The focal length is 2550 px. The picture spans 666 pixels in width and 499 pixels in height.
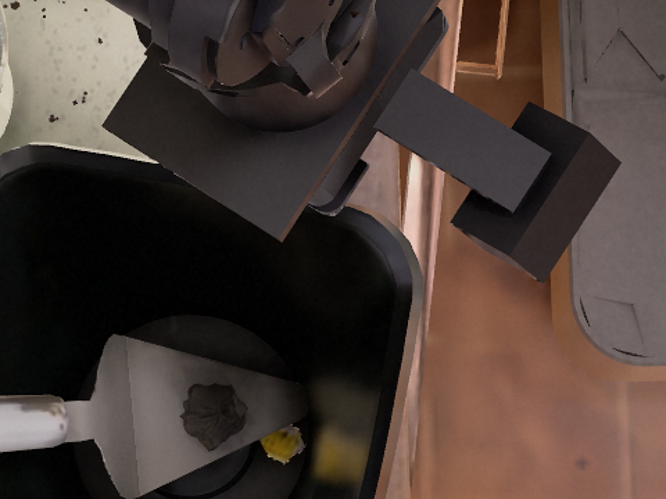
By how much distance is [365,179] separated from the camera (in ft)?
3.460

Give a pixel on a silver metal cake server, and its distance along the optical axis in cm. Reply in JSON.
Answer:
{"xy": [197, 408], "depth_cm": 98.3}

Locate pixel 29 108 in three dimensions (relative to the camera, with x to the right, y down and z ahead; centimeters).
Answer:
(-12.6, -5.8, 106.1)

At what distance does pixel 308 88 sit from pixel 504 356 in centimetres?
129.4

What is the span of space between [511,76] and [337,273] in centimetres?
106.8

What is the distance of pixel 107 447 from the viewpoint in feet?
3.070

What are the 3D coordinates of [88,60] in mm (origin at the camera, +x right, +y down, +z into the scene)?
(-102, -79, 1062)

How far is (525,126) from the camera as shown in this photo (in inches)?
28.98

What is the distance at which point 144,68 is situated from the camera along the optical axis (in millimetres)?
764

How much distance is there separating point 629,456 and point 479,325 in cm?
15.2

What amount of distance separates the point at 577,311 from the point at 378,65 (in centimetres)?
98.4

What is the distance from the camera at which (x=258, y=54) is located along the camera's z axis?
2.121ft

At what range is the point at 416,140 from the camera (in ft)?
2.397

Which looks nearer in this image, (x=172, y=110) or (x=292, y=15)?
(x=292, y=15)

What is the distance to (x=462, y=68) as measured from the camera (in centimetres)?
121.0

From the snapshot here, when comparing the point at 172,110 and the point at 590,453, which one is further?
the point at 590,453

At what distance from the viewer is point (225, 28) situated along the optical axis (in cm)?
61.0
